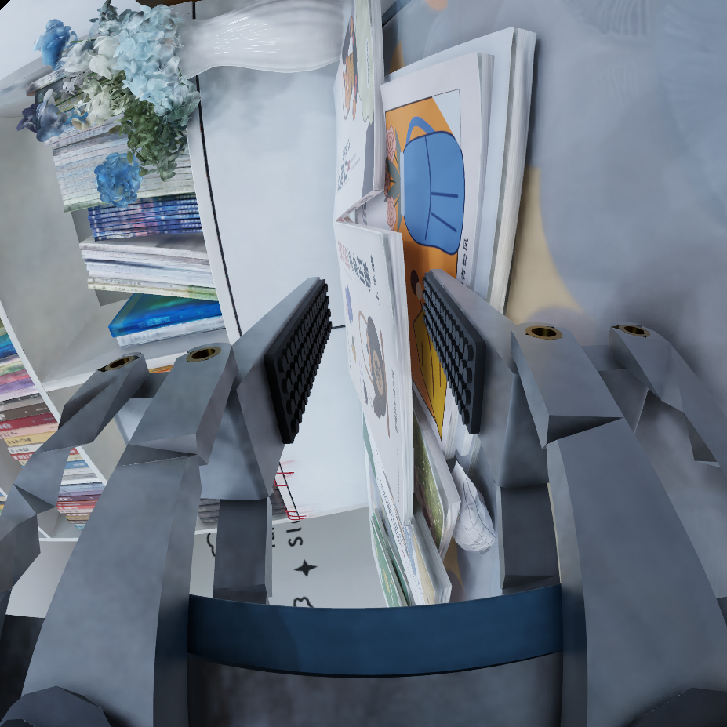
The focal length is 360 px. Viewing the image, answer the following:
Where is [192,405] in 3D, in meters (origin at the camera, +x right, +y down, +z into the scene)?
(-0.020, 0.005, 0.039)

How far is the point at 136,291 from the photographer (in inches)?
18.73

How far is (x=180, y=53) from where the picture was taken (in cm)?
21.2

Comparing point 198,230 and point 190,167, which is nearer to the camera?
point 190,167

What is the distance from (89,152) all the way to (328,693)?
0.585 meters

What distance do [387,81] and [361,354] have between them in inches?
7.77

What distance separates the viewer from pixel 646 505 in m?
0.019

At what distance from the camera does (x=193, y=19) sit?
0.203 metres

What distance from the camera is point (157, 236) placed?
49.0cm

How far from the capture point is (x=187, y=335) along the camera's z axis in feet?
1.768

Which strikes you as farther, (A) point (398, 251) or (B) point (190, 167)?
(B) point (190, 167)

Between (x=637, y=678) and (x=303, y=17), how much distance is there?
14.78 inches

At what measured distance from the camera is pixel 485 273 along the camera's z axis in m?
0.105

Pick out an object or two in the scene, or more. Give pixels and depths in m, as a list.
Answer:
- blue bouquet (150,58): 0.195 m
- green book (396,589): 0.395 m
- white vase (273,23): 0.207 m
- white book (385,405): 0.210 m
- shelved book (123,339): 0.514 m

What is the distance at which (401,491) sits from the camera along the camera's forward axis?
0.637 feet

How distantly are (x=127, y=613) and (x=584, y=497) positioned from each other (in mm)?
31

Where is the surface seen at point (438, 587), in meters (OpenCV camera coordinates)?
(0.039, 0.117, 0.162)

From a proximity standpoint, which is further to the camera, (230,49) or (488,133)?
(230,49)
